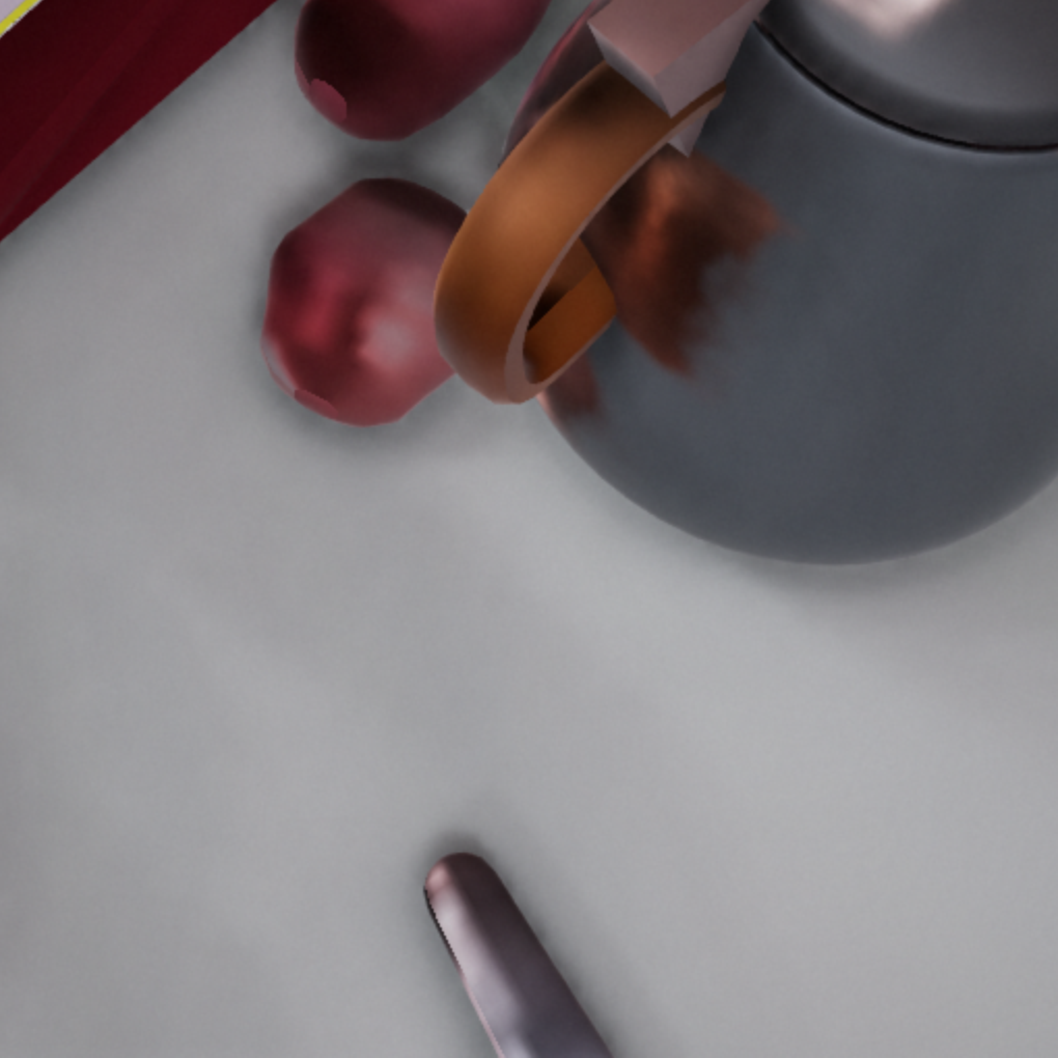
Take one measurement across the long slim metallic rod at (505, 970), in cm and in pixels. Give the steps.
Real size ≈ 2.0 cm
Edges: (469, 994), (543, 947)
Size in pixels = √((543 - 469)² + (994 - 947)²) = 88 px
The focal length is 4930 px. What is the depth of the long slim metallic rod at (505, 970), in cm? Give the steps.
Depth = focal length × real size / size in pixels = 4930 × 2.0 / 88 = 112.0 cm
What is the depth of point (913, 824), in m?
1.159
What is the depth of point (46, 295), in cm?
119.6
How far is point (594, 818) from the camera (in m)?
1.151
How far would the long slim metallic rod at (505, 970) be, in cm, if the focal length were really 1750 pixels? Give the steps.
Depth = focal length × real size / size in pixels = 1750 × 2.0 / 88 = 39.8 cm
